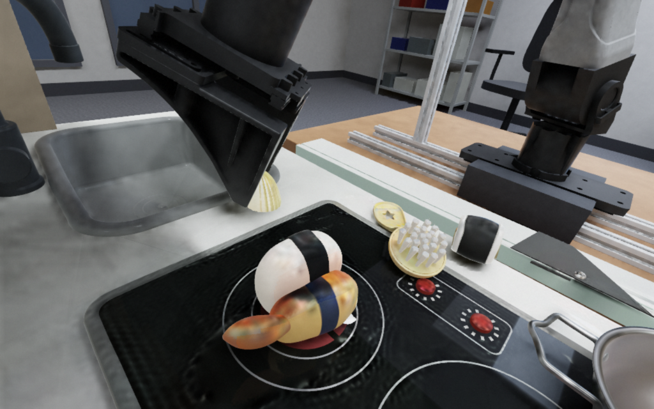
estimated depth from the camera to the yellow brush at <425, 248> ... 19cm.
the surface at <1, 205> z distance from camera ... 23cm.
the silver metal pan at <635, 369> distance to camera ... 15cm.
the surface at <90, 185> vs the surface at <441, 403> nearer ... The surface at <441, 403>.
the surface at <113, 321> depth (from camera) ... 15cm.
